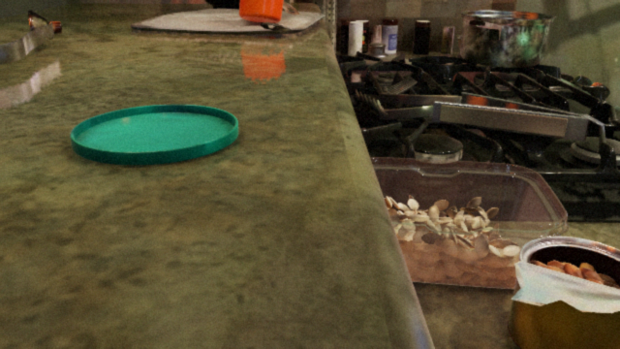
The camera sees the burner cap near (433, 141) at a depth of 0.721 m.
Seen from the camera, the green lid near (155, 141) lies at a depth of 0.282 m.
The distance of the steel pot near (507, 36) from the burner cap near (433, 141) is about 0.437 m.
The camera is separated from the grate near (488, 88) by 1.020 m.
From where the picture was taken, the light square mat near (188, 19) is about 0.696 m away.
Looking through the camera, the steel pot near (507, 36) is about 1.037 m away.
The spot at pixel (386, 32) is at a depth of 1.526 m.
